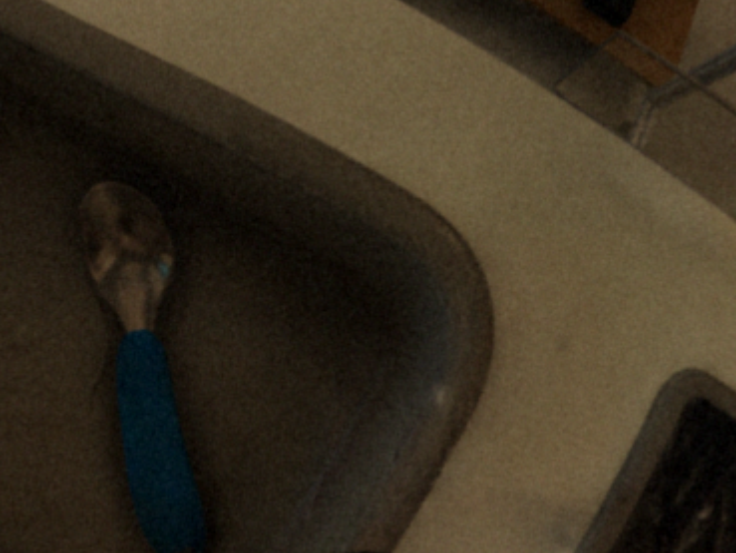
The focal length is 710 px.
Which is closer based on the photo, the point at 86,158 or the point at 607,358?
the point at 607,358

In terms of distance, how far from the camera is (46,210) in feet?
0.746

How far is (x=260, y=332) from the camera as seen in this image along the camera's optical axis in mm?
240

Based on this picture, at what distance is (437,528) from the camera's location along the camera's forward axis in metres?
0.181

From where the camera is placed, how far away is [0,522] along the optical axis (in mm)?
219

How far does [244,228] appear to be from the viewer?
0.778 feet

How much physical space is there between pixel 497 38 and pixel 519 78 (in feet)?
2.573

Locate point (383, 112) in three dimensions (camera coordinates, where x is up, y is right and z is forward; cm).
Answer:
(4.2, 0.5, 18.2)

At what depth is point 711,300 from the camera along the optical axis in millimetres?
198

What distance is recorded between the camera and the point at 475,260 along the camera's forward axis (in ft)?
0.594

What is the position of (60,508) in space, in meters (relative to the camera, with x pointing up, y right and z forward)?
(-0.084, -0.105, 0.225)

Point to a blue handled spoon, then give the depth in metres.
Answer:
(140, 270), 0.229 metres

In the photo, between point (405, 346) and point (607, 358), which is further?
point (405, 346)

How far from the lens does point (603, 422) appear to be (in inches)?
7.49

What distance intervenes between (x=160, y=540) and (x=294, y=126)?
0.144m

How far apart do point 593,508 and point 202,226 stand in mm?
154

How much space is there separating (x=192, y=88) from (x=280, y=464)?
0.133 metres
